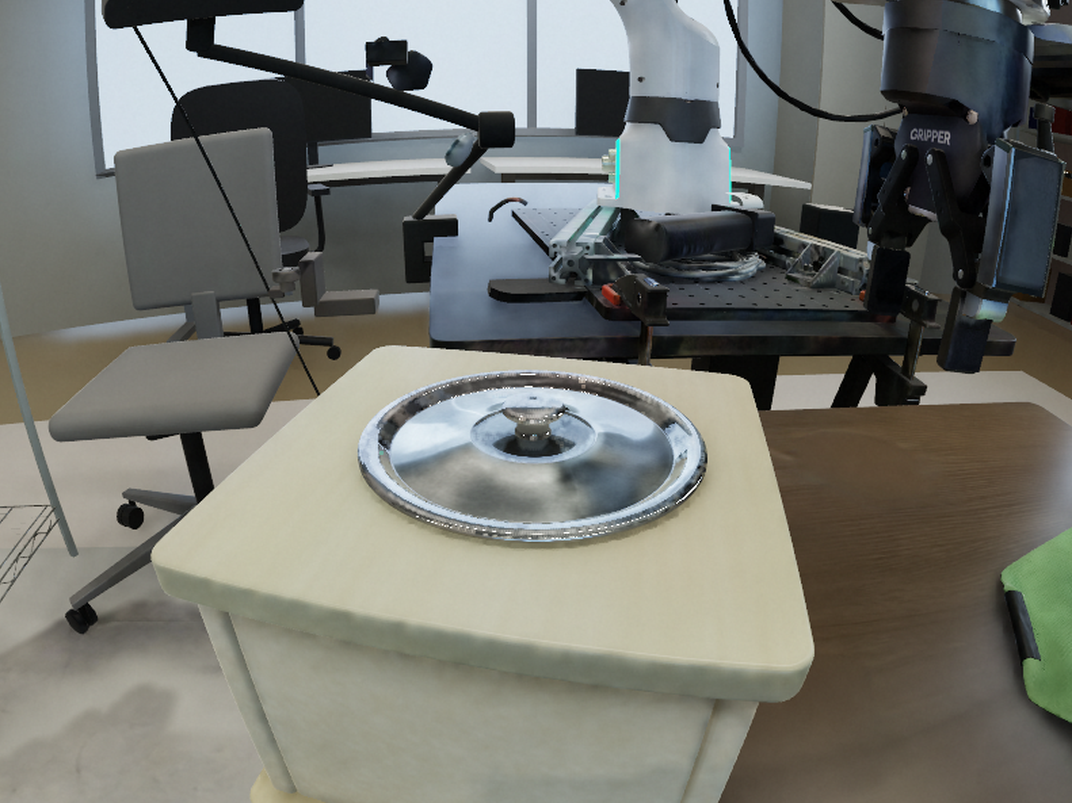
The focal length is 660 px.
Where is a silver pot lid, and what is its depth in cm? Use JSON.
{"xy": [454, 432], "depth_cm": 18.7}
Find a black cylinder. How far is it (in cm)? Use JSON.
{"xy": [706, 241], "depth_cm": 60.5}
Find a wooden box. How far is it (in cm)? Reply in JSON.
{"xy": [476, 703], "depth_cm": 14.1}
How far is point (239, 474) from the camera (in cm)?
16.9
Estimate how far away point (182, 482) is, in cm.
176.0
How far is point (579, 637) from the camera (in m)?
0.118
